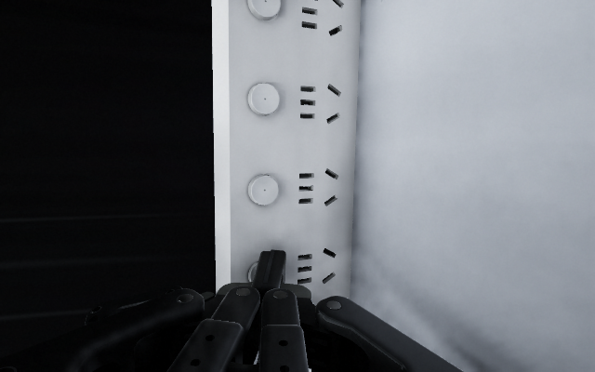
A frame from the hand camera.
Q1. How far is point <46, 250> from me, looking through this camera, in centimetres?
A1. 110.8 cm

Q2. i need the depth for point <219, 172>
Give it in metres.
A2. 0.171 m

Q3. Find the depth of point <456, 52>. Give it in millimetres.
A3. 116 mm

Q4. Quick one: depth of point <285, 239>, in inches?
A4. 6.7 in

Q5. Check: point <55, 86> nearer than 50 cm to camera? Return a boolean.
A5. False

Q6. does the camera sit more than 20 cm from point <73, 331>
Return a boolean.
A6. False

